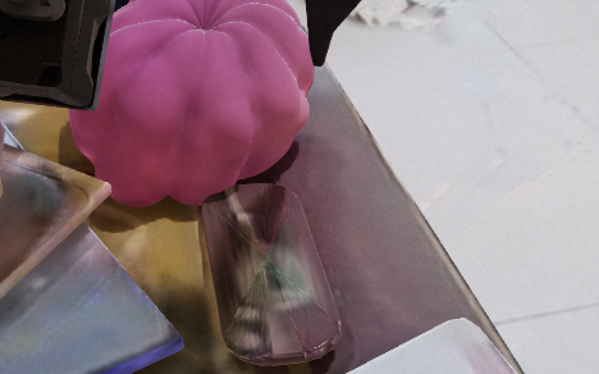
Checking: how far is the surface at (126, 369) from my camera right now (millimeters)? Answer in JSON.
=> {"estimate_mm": 239}
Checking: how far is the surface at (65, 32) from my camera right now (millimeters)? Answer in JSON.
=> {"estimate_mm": 164}
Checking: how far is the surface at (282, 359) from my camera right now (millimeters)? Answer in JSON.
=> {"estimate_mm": 244}
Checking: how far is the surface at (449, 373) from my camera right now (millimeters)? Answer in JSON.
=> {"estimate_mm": 233}
